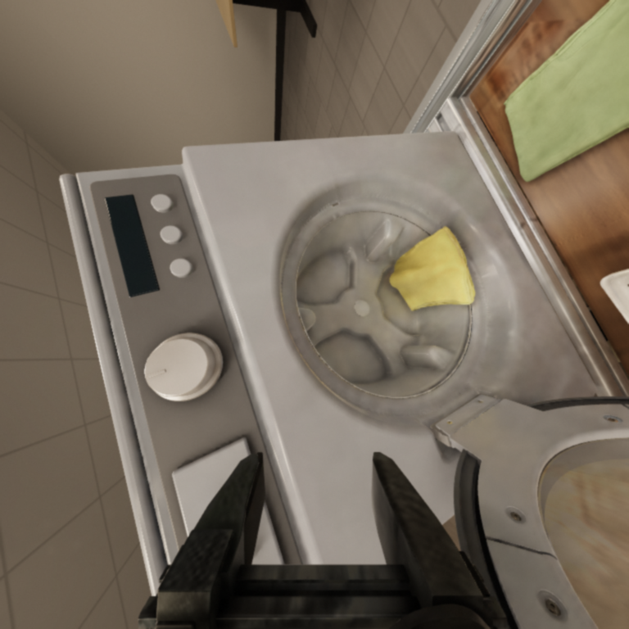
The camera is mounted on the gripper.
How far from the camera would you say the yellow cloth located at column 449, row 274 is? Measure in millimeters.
Around 254 mm
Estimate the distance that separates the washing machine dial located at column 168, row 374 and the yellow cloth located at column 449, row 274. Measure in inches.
Around 12.5 in
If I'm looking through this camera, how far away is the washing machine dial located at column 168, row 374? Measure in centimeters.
Around 13.0 cm
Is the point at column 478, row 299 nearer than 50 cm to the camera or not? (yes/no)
Yes
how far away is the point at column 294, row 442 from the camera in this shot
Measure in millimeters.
Around 141 mm
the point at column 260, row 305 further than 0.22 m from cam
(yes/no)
No
